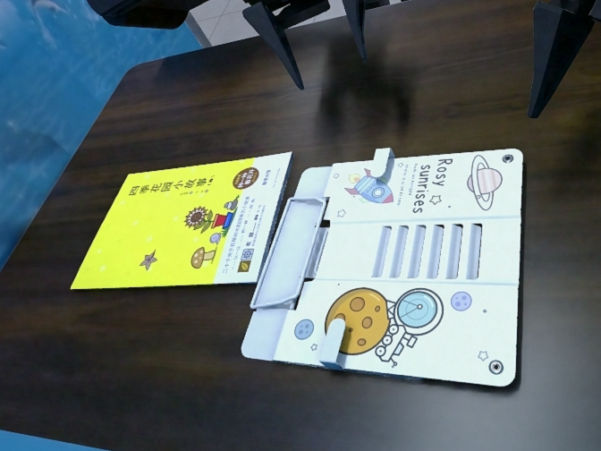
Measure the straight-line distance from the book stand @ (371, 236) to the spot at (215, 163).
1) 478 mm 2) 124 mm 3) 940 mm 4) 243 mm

4

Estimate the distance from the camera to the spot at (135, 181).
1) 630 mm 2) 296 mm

1

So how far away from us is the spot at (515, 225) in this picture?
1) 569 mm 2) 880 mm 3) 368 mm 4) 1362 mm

3

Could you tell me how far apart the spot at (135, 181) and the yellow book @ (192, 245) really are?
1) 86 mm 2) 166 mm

2

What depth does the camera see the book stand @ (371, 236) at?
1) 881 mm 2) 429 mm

2

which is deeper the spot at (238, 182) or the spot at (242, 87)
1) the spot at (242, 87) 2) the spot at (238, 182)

1

